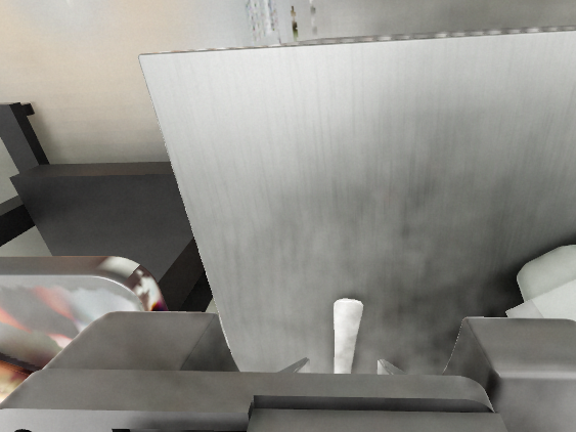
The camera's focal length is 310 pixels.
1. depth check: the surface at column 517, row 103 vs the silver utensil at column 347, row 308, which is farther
The silver utensil at column 347, row 308
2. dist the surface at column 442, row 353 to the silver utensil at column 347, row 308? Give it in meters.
0.074 meters
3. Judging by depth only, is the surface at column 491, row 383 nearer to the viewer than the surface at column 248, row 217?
Yes
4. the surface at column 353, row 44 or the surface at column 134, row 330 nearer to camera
The surface at column 134, row 330
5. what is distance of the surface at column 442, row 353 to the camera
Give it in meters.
0.193 meters
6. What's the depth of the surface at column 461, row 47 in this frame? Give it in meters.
0.102 meters
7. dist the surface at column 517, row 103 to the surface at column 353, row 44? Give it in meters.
0.073 meters
